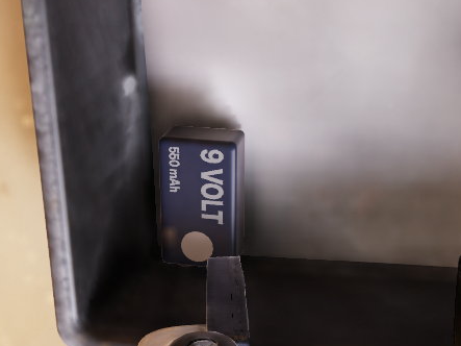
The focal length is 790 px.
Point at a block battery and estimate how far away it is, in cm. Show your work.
Location: (216, 188)
Edge pixels: (201, 127), (201, 266)
Apparent size = 266 - 127 = 139 px
Physical size ≈ 4.7 cm
Distance = focal length * physical size / apparent size = 790 * 4.7 / 139 = 26.7 cm
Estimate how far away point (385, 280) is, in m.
0.265
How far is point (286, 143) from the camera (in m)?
0.263
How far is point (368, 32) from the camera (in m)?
0.245
